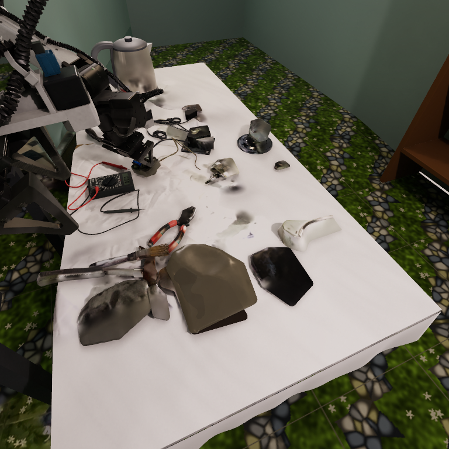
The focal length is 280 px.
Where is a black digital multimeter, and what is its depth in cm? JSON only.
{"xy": [121, 186], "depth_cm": 79.3}
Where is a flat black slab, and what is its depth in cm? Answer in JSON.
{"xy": [286, 278], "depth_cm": 62.3}
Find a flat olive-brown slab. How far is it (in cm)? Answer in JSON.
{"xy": [201, 293], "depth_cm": 58.0}
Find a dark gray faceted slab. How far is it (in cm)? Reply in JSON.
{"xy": [118, 302], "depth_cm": 56.8}
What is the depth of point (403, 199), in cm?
158.7
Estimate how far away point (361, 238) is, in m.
0.715
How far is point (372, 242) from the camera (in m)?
0.707
